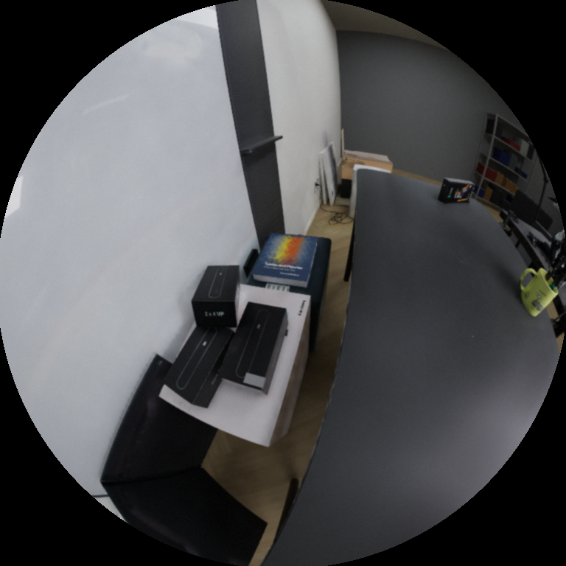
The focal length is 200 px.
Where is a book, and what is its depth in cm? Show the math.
Location: (283, 249)
Edges: (260, 255), (313, 263)
Size in pixels = sqrt((313 - 260)^2 + (263 - 255)^2) = 54 px
Real size ≈ 20.8 cm
Depth = focal length * real size / size in pixels = 200 * 20.8 / 54 = 77.0 cm
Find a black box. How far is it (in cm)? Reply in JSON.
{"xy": [461, 195], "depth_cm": 50.9}
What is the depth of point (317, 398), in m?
0.840
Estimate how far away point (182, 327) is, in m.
0.523
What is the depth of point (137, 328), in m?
0.366
